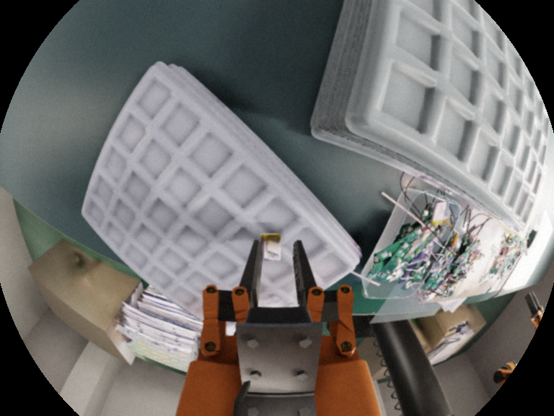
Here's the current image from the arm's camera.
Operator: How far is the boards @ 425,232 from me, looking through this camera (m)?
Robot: 0.213 metres
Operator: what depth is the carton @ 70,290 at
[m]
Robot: 0.768 metres
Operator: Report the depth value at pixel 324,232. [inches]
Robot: 8.1 inches
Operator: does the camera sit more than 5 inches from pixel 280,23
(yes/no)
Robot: yes
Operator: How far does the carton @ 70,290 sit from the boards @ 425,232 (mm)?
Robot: 1871 millimetres
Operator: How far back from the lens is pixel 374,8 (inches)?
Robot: 2.6 inches
